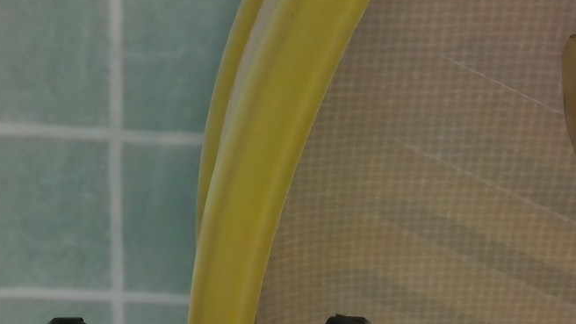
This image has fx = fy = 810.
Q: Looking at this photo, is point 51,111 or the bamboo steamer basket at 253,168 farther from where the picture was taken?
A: Point 51,111 is more distant.
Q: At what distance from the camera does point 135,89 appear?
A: Roughly 0.173 m.
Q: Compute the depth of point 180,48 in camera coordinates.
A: Estimated at 0.171 m.
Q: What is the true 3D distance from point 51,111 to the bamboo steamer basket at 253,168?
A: That's roughly 0.106 m.
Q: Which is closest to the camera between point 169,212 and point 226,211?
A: Point 226,211 is the nearer one.
